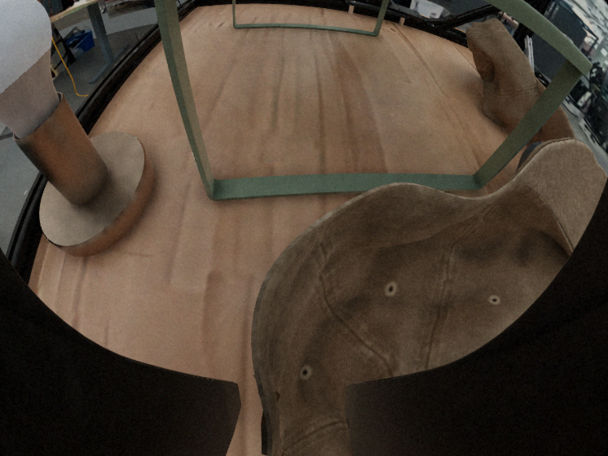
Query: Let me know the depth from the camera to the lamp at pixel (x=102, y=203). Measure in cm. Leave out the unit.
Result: 13.1
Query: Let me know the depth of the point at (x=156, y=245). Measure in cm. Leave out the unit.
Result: 14.4
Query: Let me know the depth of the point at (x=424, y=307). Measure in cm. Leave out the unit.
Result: 13.2
